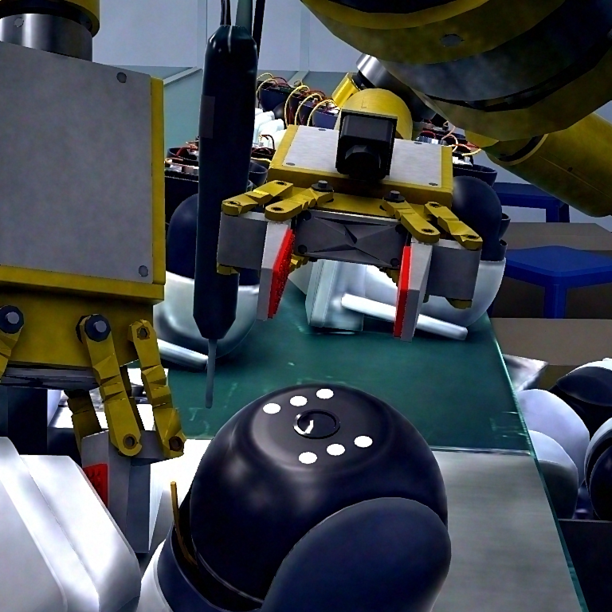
Distance to the spot at pixel <534, 502> exceeds distance to the spot at pixel <302, 565> by how much?
[A] 19 cm
[B] 87 cm
[C] 9 cm
[D] 41 cm
Answer: [D] 41 cm
As seen in the photo, which lies farther from the camera: the spot at pixel <312, 406> or the spot at pixel <387, 156>?
[A] the spot at pixel <312, 406>
[B] the spot at pixel <387, 156>
Answer: [B] the spot at pixel <387, 156>
What's the depth to the spot at pixel <609, 79>?
[A] 34 cm
[B] 132 cm
[C] 67 cm
Answer: [A] 34 cm
The spot at pixel <596, 107> — depth?
[A] 208 cm
[B] 34 cm
[C] 114 cm
[D] 63 cm
Answer: [B] 34 cm
Looking at this photo, what's the depth of the spot at pixel <213, 102>?
[A] 147 cm
[B] 83 cm
Answer: [B] 83 cm
How far apart, point to point, are the spot at pixel <312, 406> and the spot at pixel <387, 156>?
[A] 16 cm
[B] 27 cm
Answer: [A] 16 cm
